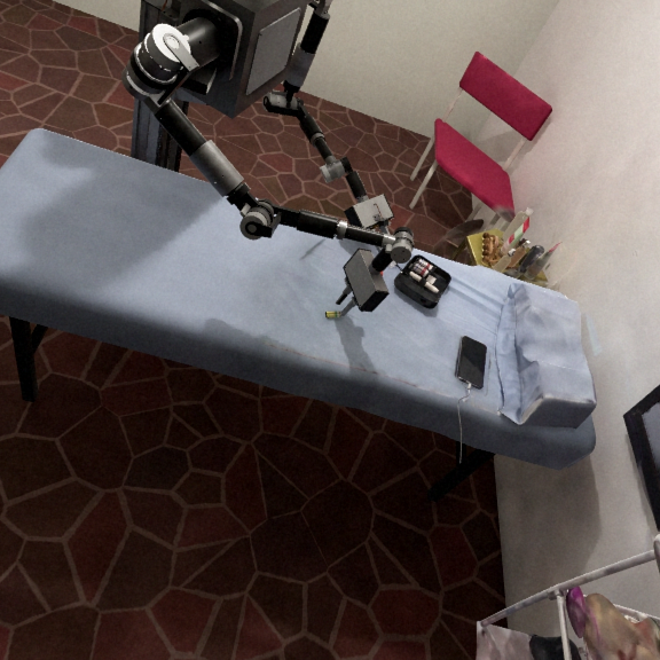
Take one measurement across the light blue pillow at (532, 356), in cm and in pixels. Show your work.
Actual size ≈ 25.7 cm
Opposite edges: (496, 358), (584, 354)
Apparent size = √((584 − 496)² + (358 − 354)²) = 88 px
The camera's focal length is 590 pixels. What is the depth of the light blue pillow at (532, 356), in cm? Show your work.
Depth = focal length × actual size / apparent size = 590 × 25.7 / 88 = 172.3 cm
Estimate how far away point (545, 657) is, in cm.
157.6
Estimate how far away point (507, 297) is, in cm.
194.4
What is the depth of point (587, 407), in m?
1.635
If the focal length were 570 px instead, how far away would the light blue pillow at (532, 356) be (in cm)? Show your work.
Depth = focal length × actual size / apparent size = 570 × 25.7 / 88 = 166.5 cm
